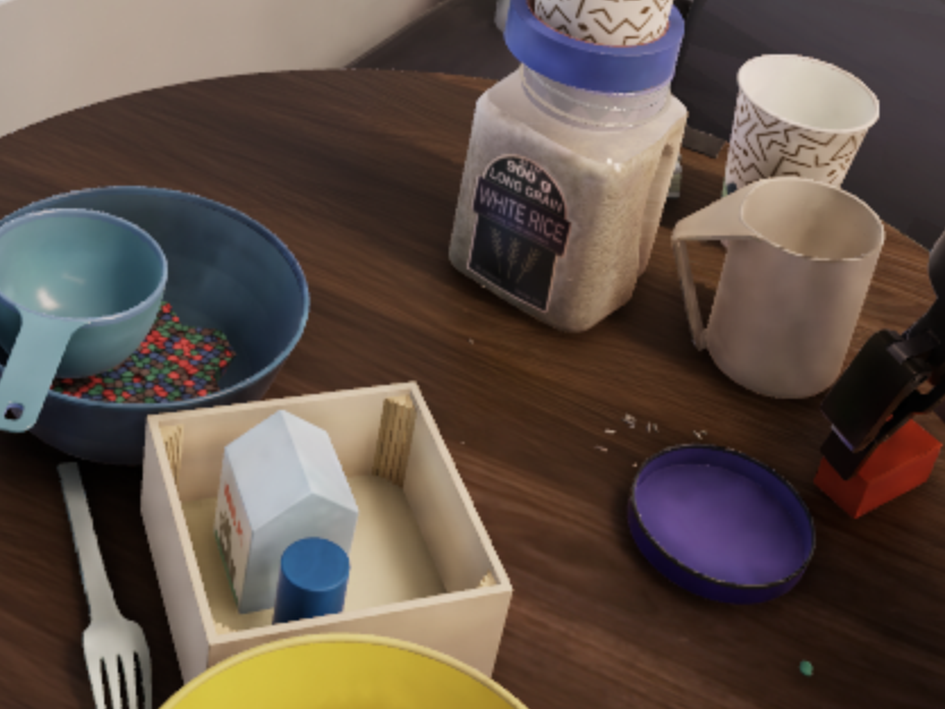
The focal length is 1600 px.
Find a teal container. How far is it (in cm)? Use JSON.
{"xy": [84, 309], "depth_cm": 84.6}
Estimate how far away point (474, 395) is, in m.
0.870
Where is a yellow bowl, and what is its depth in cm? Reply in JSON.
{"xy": [248, 707], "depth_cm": 62.7}
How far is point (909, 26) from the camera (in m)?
2.161
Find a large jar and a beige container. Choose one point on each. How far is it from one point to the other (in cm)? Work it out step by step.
Large jar: pixel (545, 186), depth ≈ 88.5 cm
Beige container: pixel (812, 252), depth ≈ 93.3 cm
Gap across the image ≈ 16.3 cm
Depth gap = 93.3 - 88.5 = 4.8 cm
Total distance = √(gap across the image² + depth gap²) = √(16.3² + 4.8²) = 17.0 cm
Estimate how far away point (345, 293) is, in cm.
92.7
